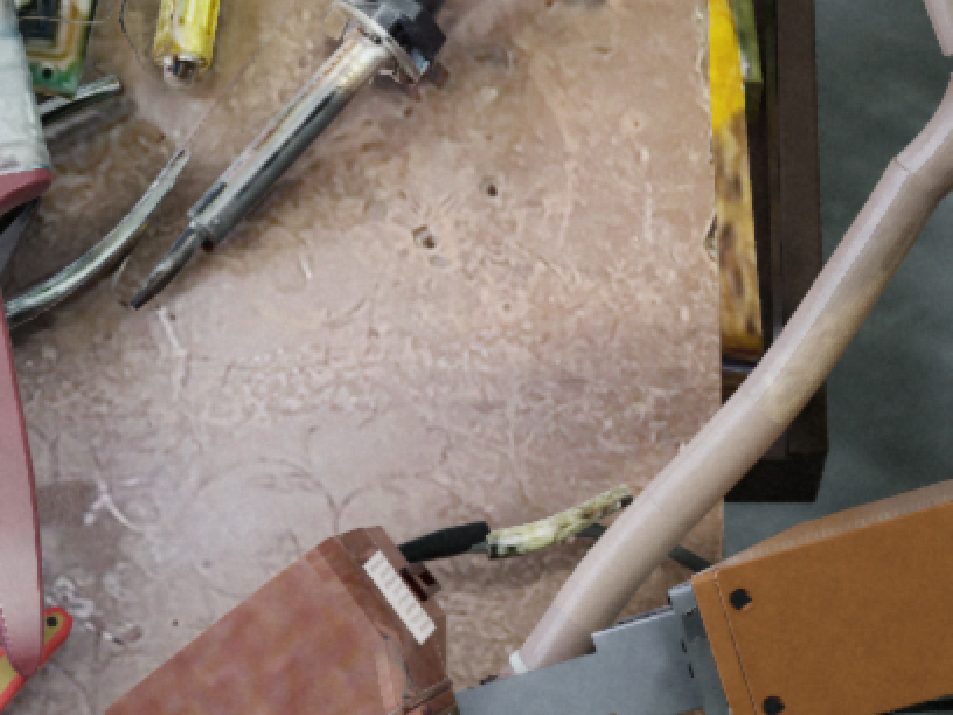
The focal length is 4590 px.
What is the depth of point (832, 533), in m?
1.095
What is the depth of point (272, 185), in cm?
133.3
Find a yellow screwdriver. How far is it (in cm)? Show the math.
Pixel: (202, 5)
Edge pixels: (158, 12), (216, 21)
Size in pixels = sqrt((216 - 158)**2 + (21 - 12)**2) = 59 px
Real size ~ 1.7 cm
Depth = focal length * real size / size in pixels = 4590 * 1.7 / 59 = 132.3 cm
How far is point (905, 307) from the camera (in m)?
2.188
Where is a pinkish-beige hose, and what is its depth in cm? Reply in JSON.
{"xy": [582, 615], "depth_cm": 117.5}
